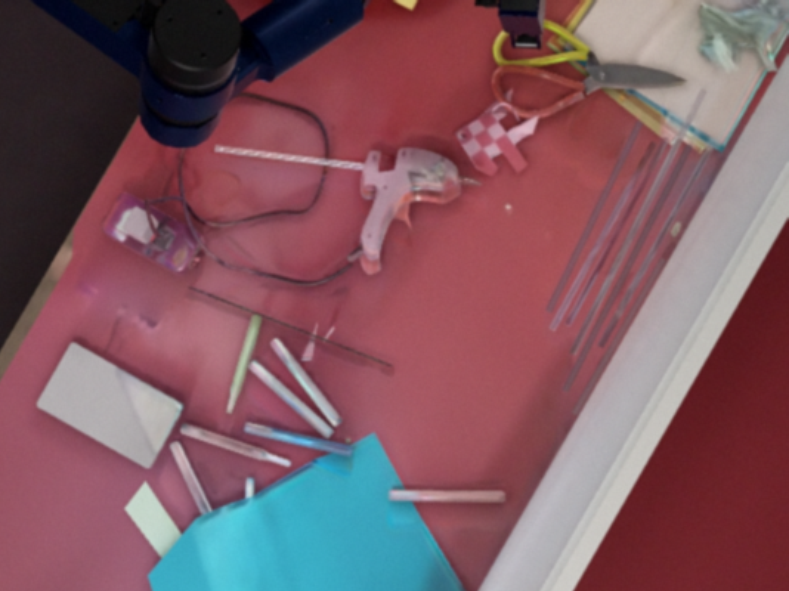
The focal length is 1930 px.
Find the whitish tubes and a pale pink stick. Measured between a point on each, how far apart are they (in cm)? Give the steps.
Whitish tubes: pixel (278, 344), depth ≈ 213.0 cm
Pale pink stick: pixel (399, 494), depth ≈ 210.5 cm
Gap in the image plane ≈ 20.9 cm
Depth gap = 213.0 − 210.5 = 2.5 cm
Total distance = √(gap in the image plane² + depth gap²) = √(20.9² + 2.5²) = 21.0 cm
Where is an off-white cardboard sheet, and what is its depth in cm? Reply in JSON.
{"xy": [658, 45], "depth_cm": 212.8}
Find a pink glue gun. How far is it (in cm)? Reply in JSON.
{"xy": [378, 173], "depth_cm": 212.5}
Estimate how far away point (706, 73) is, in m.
2.12
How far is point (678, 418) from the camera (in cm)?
210.1
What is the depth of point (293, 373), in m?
2.13
